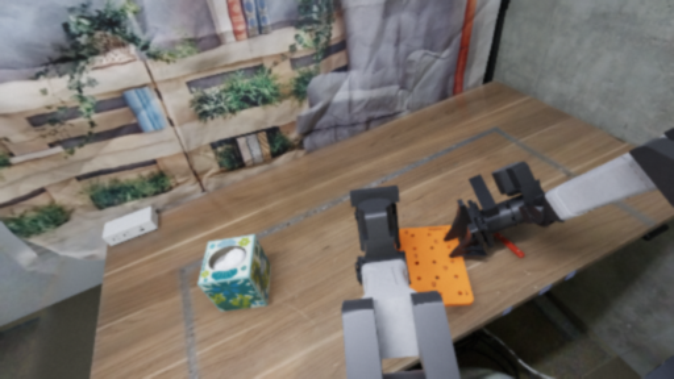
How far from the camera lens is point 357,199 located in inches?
24.47

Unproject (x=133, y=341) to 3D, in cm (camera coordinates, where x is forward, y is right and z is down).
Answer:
(75.6, -46.0, 34.4)

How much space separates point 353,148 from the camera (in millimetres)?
1140

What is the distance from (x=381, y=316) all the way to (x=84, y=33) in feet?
2.72

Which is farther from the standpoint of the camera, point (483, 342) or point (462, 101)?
point (483, 342)

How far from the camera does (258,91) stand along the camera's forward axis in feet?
3.10

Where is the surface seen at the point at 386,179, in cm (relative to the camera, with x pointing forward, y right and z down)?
(100.0, 14.8, -3.0)

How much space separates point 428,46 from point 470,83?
0.28 meters

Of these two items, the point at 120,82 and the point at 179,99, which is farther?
the point at 179,99

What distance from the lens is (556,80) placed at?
3.553 ft

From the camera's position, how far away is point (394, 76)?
3.655 feet

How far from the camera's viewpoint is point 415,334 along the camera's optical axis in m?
0.31

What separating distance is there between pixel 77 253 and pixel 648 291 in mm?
1863

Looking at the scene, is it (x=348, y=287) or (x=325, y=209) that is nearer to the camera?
(x=348, y=287)

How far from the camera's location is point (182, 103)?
34.39 inches

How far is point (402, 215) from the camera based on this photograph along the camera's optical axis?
89.1cm

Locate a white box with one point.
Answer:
[136, 220]

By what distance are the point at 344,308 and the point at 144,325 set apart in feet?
2.28

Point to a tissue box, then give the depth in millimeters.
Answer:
[224, 273], 692 millimeters
